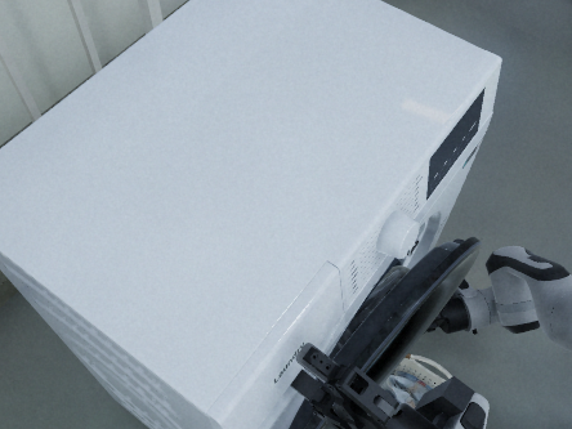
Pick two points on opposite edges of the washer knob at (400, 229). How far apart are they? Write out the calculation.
True size ~ 4.9 cm
Endpoints: (388, 254), (407, 216)
Size in pixels = sqrt((407 - 388)**2 + (254 - 216)**2) = 42 px
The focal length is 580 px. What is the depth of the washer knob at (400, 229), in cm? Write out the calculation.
Distance from the camera = focal length * true size / size in pixels = 580 * 4.9 / 42 = 67.7 cm
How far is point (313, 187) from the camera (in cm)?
66.7
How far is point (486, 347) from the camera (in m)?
1.472
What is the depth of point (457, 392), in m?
0.581
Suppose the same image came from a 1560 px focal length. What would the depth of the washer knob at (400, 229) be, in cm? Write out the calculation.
Distance from the camera = focal length * true size / size in pixels = 1560 * 4.9 / 42 = 182.0 cm
